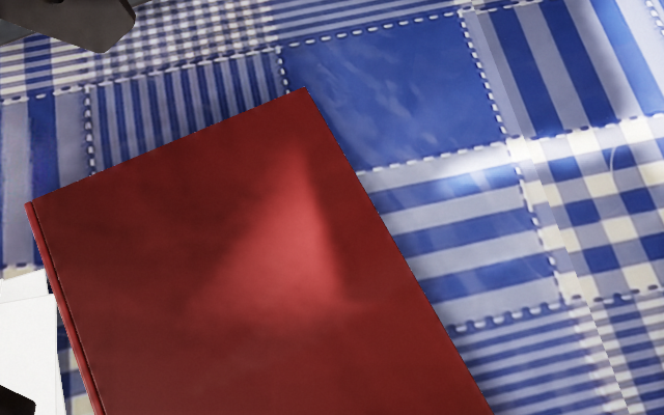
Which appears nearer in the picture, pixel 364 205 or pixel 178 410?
pixel 178 410

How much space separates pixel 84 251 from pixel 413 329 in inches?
4.26

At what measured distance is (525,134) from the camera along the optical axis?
24.8 cm

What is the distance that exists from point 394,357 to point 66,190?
0.401 ft

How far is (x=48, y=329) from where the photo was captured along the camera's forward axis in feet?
0.709

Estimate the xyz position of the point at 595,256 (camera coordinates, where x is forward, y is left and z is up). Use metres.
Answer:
(0.229, -0.089, -0.017)

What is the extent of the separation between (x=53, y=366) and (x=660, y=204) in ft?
0.690

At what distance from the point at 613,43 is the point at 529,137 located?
57 millimetres

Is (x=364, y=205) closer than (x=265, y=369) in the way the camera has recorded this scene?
No

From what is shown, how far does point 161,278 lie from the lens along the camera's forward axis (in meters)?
0.214

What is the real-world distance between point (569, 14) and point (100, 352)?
8.51 inches

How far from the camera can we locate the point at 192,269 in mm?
215

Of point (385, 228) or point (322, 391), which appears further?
point (385, 228)

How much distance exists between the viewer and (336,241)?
21.9cm

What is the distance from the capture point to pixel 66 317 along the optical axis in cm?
20.9

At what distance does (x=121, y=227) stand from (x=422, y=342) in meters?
0.104

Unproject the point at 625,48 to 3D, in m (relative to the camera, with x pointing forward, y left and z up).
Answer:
(0.263, -0.115, 0.062)

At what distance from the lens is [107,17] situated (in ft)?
0.500

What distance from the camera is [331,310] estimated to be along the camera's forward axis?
0.209 m

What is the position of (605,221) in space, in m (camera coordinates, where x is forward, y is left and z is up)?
(0.234, -0.095, -0.005)

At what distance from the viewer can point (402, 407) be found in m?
0.197
